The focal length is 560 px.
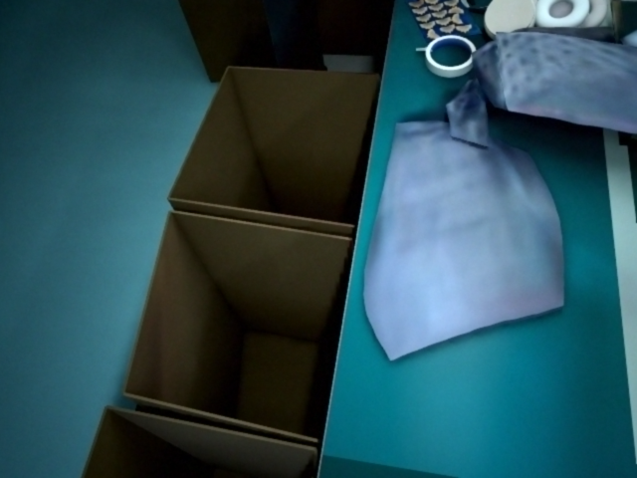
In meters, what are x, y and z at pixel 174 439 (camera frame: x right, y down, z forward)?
(-0.280, 0.391, 1.100)

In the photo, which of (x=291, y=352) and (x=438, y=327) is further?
(x=291, y=352)

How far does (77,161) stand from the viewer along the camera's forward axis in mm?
2068

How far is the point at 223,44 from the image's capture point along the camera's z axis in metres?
2.024

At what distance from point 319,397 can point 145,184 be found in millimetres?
977

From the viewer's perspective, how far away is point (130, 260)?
5.987 ft

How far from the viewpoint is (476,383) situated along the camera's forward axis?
765mm

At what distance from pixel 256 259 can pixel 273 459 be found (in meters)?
0.402

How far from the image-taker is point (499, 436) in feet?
2.388

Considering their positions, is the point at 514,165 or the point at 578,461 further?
the point at 514,165

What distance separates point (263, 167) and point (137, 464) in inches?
32.84

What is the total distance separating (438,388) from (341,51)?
1.486m

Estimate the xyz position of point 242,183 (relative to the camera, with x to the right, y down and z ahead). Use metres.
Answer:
(-0.198, -0.144, 1.469)

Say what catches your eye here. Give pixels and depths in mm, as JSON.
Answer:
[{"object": "printed bag", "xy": [583, 75], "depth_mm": 880}, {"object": "white tape roll", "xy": [469, 49], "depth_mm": 1064}]

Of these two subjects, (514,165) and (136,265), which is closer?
(514,165)

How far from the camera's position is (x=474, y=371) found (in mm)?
773

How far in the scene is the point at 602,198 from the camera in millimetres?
884

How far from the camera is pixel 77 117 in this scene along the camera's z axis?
86.01 inches
